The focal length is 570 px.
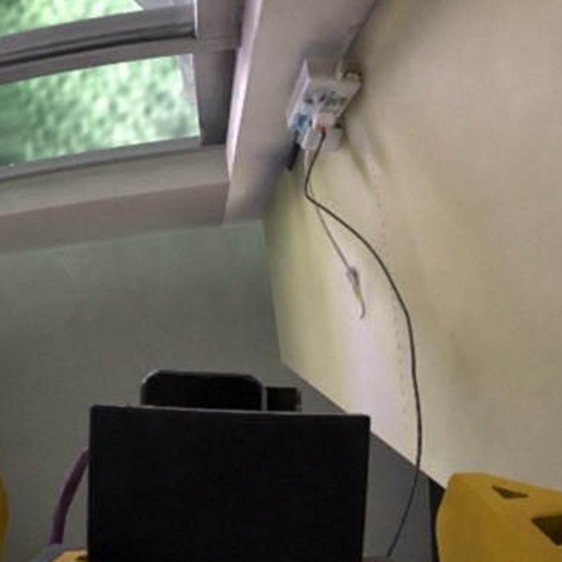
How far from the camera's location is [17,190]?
5.083 feet

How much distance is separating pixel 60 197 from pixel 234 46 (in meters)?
0.92

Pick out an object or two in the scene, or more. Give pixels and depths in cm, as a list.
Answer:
- black rectangular slab (210, 498): 8.8 cm

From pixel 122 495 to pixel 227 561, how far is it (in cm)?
2.1

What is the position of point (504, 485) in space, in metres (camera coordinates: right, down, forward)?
(0.037, 0.033, 0.084)

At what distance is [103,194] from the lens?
1.58 m

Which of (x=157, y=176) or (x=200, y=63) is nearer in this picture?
(x=200, y=63)

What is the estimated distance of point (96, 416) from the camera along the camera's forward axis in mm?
89

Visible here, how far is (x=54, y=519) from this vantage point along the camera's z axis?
0.21m

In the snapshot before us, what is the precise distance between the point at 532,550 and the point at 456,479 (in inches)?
1.14

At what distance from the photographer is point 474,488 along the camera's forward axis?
83mm

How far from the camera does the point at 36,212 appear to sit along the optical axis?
1.60 meters

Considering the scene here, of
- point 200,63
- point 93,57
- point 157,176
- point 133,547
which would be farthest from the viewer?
point 157,176

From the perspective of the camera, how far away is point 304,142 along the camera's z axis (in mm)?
851

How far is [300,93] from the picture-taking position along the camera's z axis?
775 mm

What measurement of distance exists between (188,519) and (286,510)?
16 mm

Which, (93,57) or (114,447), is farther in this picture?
(93,57)

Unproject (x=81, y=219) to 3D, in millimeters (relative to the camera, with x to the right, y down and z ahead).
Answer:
(-687, -214, 1864)
